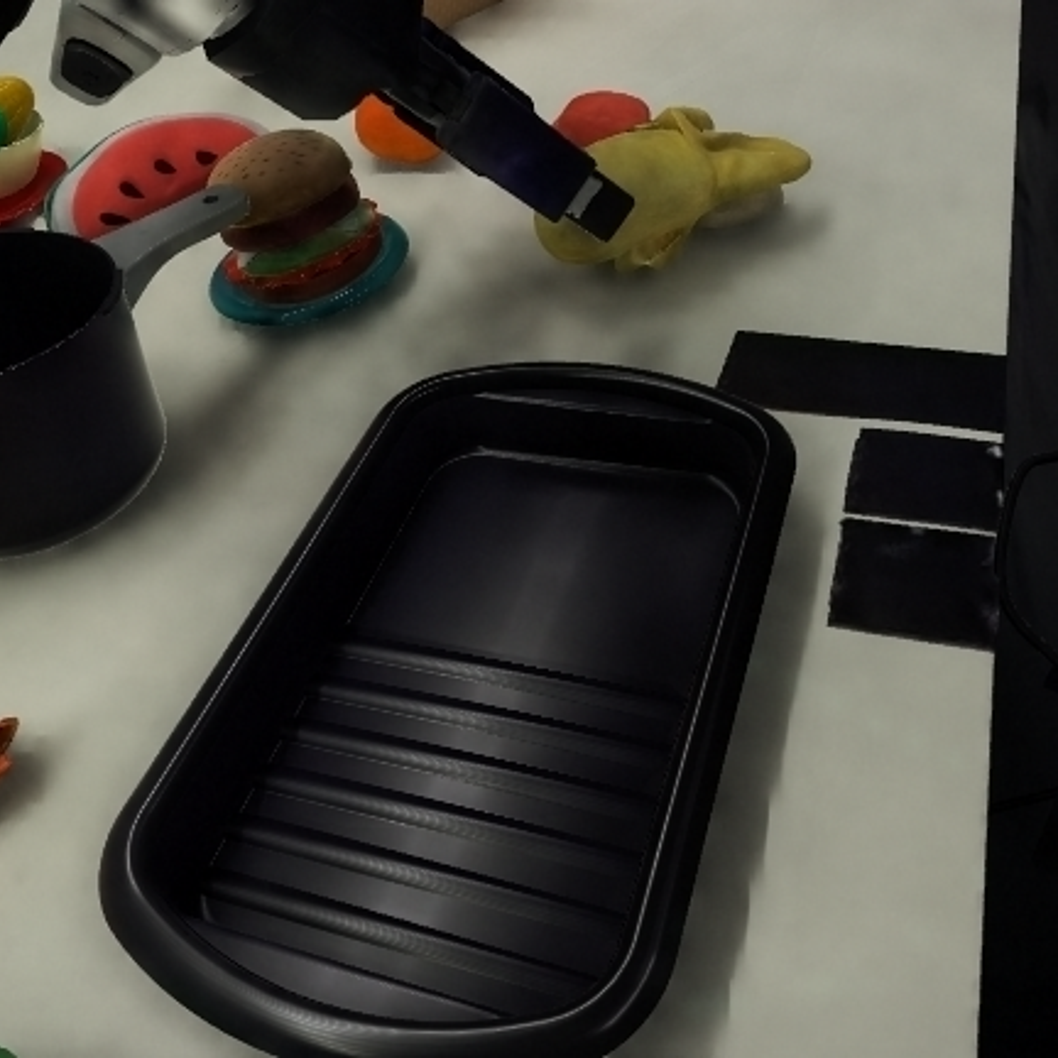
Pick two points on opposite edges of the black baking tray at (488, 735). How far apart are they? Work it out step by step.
Actual size ≈ 15.0 cm
Opposite edges: (223, 654), (719, 776)
Apparent size = sqrt((719 - 223)^2 + (776 - 654)^2) = 511 px
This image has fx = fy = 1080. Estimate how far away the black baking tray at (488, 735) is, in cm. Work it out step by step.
Distance = focal length * actual size / apparent size = 1080 * 15.0 / 511 = 31.7 cm
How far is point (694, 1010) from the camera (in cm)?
26.5
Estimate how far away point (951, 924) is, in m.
0.27
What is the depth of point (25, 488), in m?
0.39
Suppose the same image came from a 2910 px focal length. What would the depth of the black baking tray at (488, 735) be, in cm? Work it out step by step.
Distance = focal length * actual size / apparent size = 2910 * 15.0 / 511 = 85.4 cm
